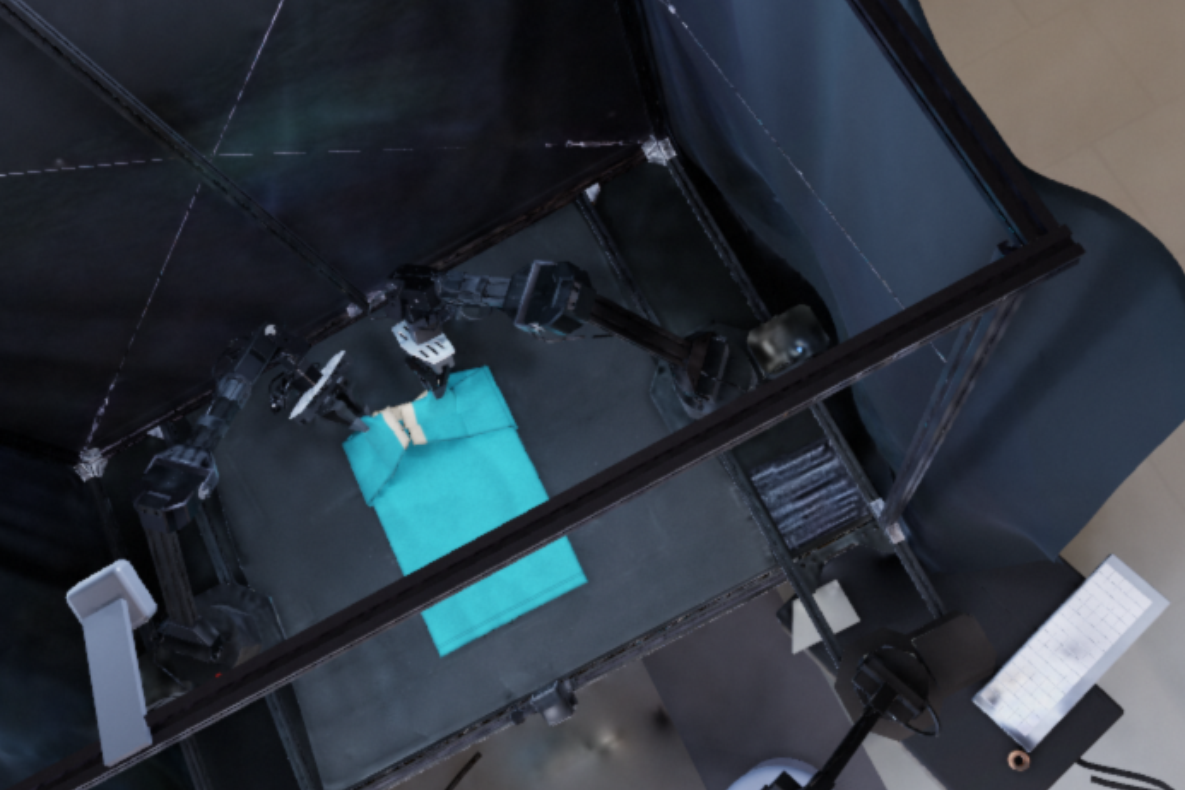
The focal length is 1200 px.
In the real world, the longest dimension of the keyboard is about 34 centimeters.
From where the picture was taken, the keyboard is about 198 centimeters away.
